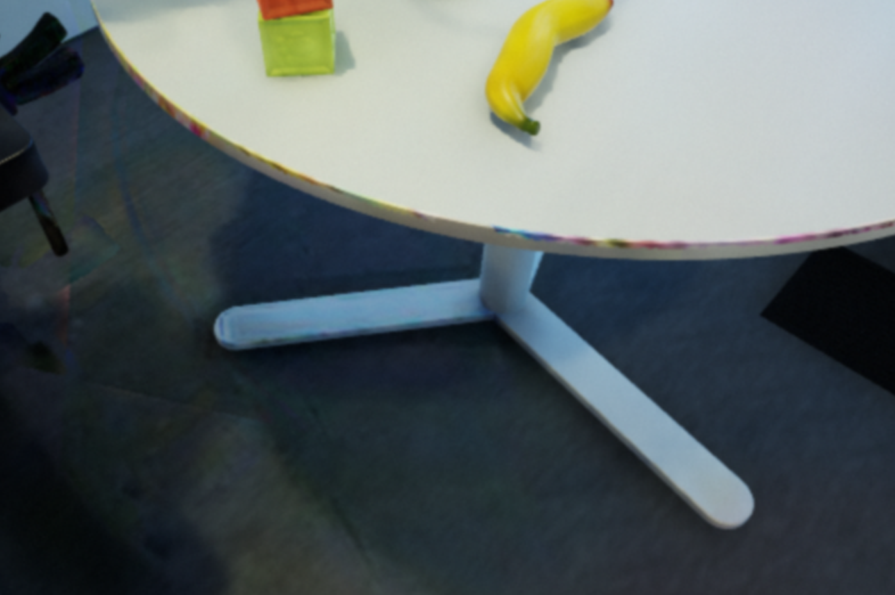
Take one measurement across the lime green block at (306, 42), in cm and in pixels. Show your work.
Actual size ≈ 5.6 cm
Opposite edges: (260, 42), (334, 42)
Size in the image = 334 − 260 = 74 px
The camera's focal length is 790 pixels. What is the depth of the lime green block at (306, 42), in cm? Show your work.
Distance = focal length × actual size ÷ size in the image = 790 × 5.6 ÷ 74 = 59.8 cm
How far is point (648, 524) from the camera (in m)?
1.109
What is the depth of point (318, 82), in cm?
61.8
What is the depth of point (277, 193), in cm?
157.6
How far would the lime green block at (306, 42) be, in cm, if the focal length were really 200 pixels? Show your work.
Distance = focal length × actual size ÷ size in the image = 200 × 5.6 ÷ 74 = 15.1 cm
